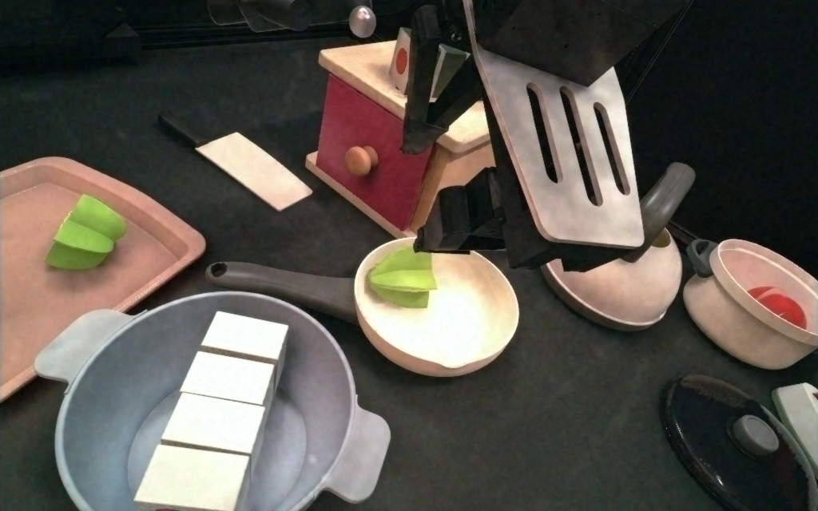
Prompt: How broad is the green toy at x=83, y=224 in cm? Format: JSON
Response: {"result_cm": 3.2}

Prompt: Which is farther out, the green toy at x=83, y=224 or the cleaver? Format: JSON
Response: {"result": "cleaver"}

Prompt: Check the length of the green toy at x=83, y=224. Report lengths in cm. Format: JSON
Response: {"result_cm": 4.8}

